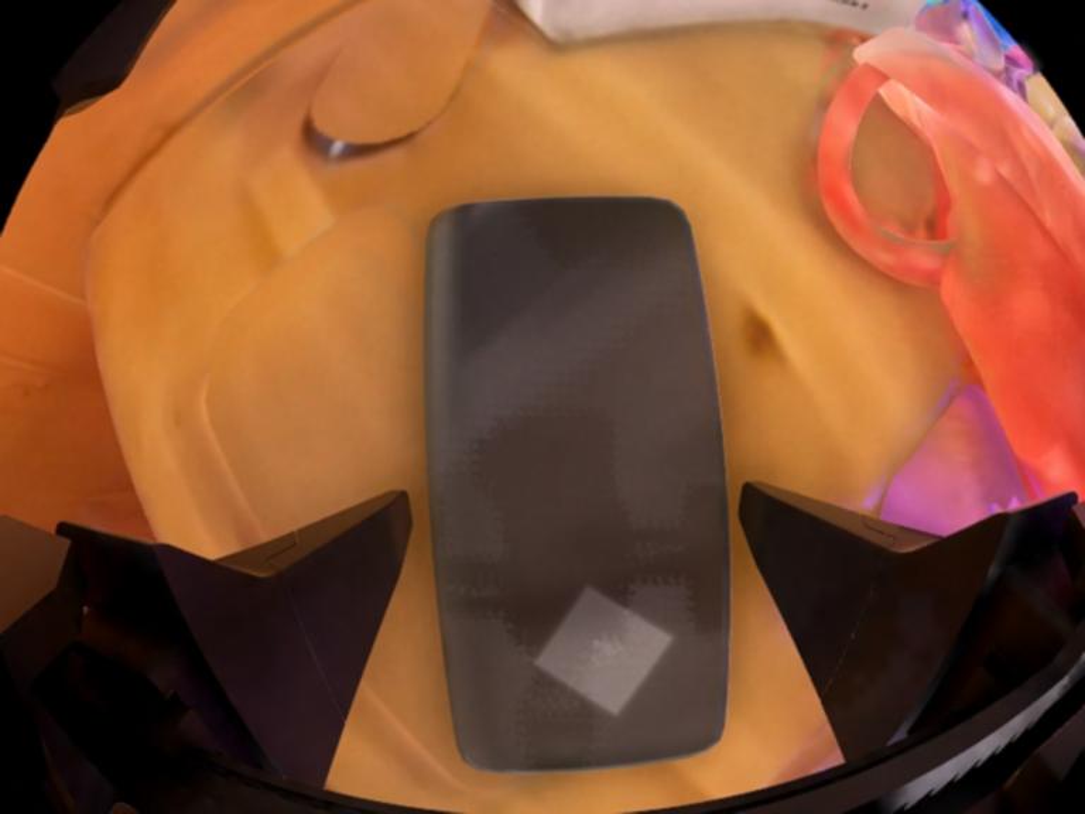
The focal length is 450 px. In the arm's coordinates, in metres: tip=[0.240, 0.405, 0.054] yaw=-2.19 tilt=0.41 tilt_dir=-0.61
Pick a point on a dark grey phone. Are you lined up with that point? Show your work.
Dark grey phone: pixel (533, 291)
Spot straight below the gripper: (576, 507)
Gap right in the picture ≈ -0.011 m
Gap up in the picture ≈ 0.055 m
Picture right, in the arm's axes = (cos(yaw), sin(yaw)) = (cos(-2.19), sin(-2.19)) = (-0.580, -0.814)
Picture up, in the arm's axes = (-sin(yaw), cos(yaw)) = (0.814, -0.580)
Move = gap right × picture right + gap up × picture up = -0.011 × (-0.580, -0.814) + 0.055 × (0.814, -0.580) = (0.051, -0.023) m
Target = tip + move = (0.240, 0.405) + (0.051, -0.023) = (0.291, 0.382) m
Distance to move = √(0.051² + (-0.023)²) = 0.056 m
Lined up (within 0.02 m)? 0.056 ≥ 0.02, so no
